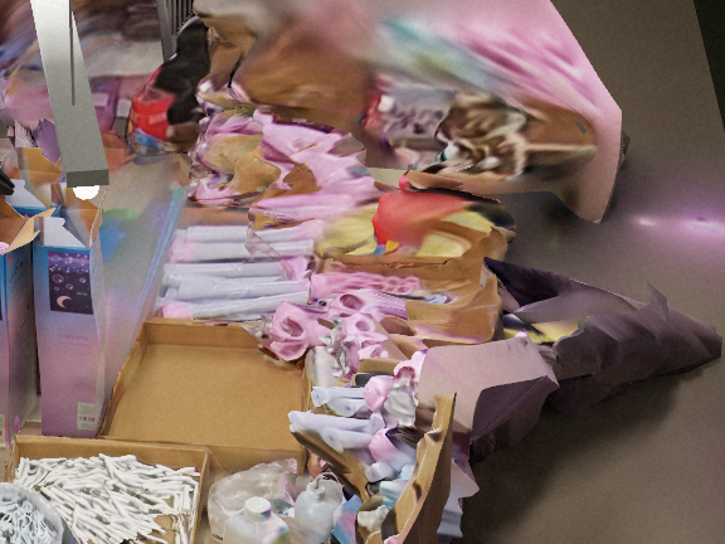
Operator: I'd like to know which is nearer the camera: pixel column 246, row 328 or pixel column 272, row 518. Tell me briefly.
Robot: Pixel column 272, row 518, by the look of it.
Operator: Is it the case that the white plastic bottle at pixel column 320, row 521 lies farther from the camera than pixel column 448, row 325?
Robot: no
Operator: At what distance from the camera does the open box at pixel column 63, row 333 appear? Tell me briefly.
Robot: Close to 3.18 m.
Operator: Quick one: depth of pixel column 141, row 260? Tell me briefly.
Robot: About 3.80 m.
